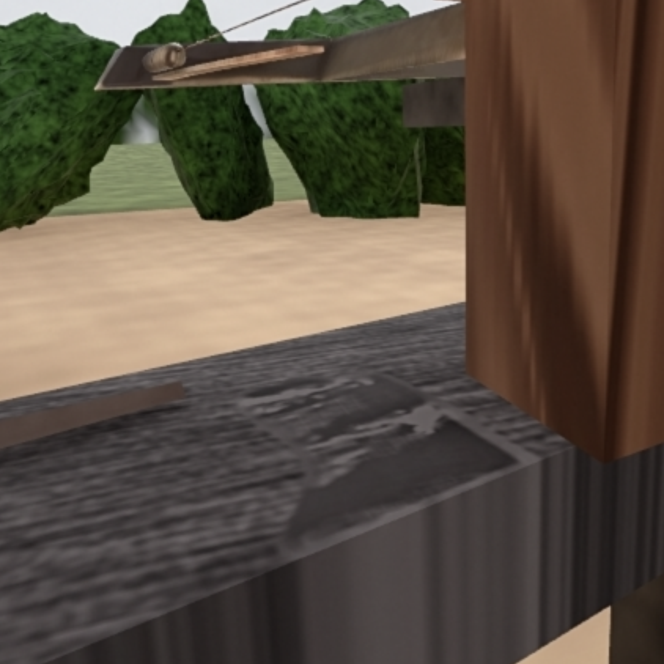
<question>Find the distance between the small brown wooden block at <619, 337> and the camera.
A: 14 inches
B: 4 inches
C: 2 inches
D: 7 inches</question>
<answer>D</answer>
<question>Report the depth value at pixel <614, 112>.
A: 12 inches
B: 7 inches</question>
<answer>B</answer>
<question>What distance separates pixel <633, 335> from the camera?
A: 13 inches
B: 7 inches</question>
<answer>B</answer>
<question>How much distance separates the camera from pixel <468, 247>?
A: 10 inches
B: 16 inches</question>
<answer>A</answer>
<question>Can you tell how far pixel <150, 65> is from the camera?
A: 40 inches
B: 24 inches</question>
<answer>B</answer>
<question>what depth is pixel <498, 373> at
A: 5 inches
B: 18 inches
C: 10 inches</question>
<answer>C</answer>
